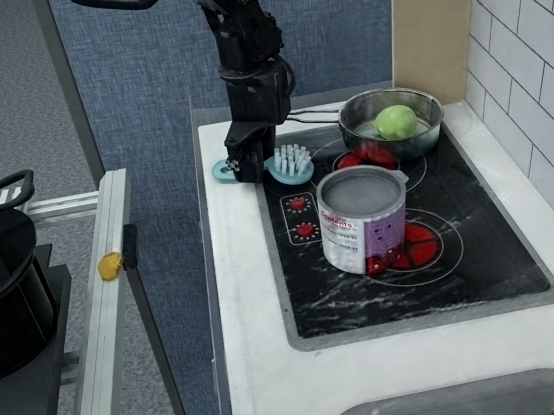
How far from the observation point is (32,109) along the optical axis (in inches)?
87.25

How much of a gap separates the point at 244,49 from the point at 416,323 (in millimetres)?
249

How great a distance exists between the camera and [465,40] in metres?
0.644

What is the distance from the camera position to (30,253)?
41.6 cm

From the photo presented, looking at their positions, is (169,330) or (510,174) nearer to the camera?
(510,174)

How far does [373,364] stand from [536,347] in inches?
4.19

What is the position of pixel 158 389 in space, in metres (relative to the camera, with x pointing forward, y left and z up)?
(1.235, 0.221, -0.340)

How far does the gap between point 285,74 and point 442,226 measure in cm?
18.0

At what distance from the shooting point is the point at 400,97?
0.657 metres

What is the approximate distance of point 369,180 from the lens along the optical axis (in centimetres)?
50.8

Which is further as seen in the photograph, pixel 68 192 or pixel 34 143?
pixel 34 143

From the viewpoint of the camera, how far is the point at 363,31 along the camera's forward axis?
75.6cm

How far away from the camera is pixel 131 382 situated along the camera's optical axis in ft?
4.118

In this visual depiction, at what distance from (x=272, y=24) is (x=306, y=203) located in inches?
6.01

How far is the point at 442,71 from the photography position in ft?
2.166

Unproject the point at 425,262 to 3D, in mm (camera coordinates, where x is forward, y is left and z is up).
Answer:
(498, -112, -41)

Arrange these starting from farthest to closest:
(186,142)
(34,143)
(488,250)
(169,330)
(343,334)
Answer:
(34,143)
(169,330)
(186,142)
(488,250)
(343,334)
